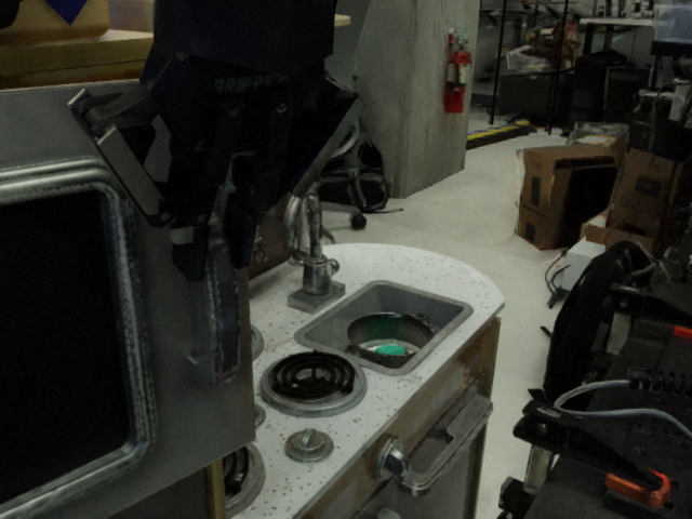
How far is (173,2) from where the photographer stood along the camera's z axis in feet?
0.787

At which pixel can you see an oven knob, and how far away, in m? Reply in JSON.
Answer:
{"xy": [397, 458], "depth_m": 0.769}

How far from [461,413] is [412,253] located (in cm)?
34.6

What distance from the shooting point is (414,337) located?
1028 millimetres

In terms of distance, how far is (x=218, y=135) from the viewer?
0.276m

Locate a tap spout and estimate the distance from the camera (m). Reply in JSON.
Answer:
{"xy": [317, 226], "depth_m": 1.000}

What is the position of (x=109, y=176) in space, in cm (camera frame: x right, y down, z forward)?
(-11.0, -3.8, 30.8)

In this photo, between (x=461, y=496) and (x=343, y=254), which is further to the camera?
(x=343, y=254)

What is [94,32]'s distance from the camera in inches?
13.78

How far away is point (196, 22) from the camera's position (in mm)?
238

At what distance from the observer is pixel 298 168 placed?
0.331 meters

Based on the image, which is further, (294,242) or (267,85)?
(294,242)

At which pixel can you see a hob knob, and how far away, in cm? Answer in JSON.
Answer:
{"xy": [304, 439], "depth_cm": 70.8}

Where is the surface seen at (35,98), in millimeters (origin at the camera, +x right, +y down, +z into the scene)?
(-134, -69, 286)

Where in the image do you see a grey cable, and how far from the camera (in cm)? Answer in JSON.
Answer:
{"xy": [558, 400], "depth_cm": 52.4}

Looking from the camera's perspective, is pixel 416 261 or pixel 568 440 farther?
pixel 416 261

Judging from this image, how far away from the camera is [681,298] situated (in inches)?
30.23

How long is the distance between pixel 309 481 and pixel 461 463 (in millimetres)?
476

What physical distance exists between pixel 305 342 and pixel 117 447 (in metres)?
0.564

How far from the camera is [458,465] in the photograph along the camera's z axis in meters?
1.075

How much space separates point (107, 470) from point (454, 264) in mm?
912
